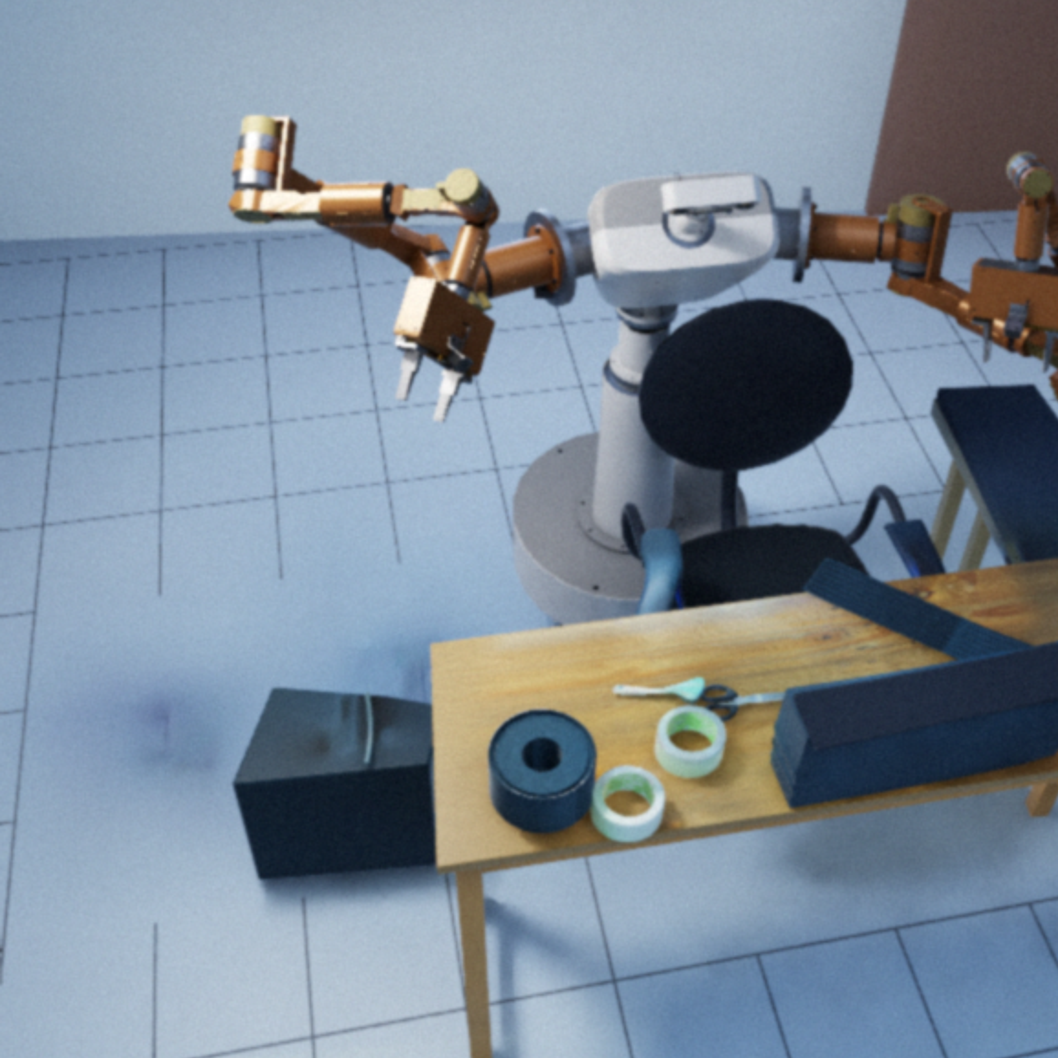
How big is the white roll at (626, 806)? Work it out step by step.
True span ≈ 11.2 cm
Edge pixels: (622, 841), (632, 767)
Span in the image = √((632 - 622)² + (841 - 767)²) = 75 px
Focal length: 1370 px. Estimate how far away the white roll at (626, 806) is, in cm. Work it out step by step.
Depth = focal length · true span / span in the image = 1370 · 11.2 / 75 = 204.6 cm
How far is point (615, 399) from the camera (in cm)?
279.1
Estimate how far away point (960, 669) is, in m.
2.029
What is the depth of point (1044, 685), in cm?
201.4
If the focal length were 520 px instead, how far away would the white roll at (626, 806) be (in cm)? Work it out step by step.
Depth = focal length · true span / span in the image = 520 · 11.2 / 75 = 77.7 cm
